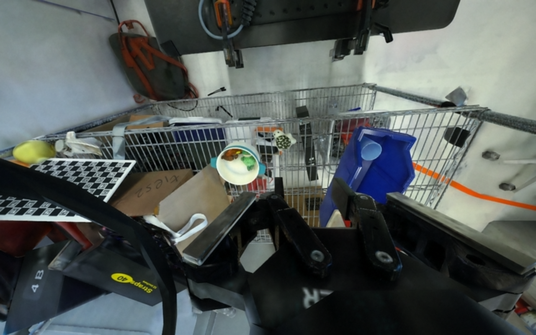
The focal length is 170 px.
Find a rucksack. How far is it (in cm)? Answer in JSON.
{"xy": [137, 52], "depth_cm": 93.3}
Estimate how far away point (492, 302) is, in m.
0.07
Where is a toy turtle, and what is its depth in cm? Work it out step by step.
Position in the image: (281, 142)
Edge pixels: (275, 130), (289, 147)
Apparent span = sqrt((289 - 275)^2 + (147 - 130)^2) = 22 px
Physical span ≈ 6.4 cm
Depth = focal length * physical span / apparent span = 170 * 6.4 / 22 = 49.5 cm
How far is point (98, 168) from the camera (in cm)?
51.5
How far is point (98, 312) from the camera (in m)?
0.63
